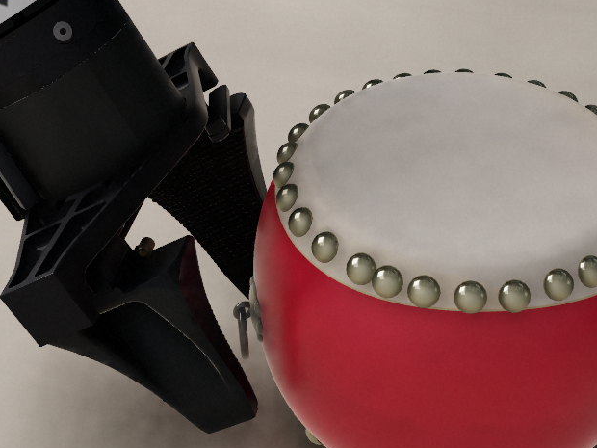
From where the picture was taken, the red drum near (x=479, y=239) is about 12.9 in away.
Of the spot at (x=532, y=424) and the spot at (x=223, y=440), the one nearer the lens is the spot at (x=532, y=424).
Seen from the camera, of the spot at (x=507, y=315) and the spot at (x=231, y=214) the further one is the spot at (x=231, y=214).
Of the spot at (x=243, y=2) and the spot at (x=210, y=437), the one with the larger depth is the spot at (x=243, y=2).
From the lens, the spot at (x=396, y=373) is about 13.0 in away.
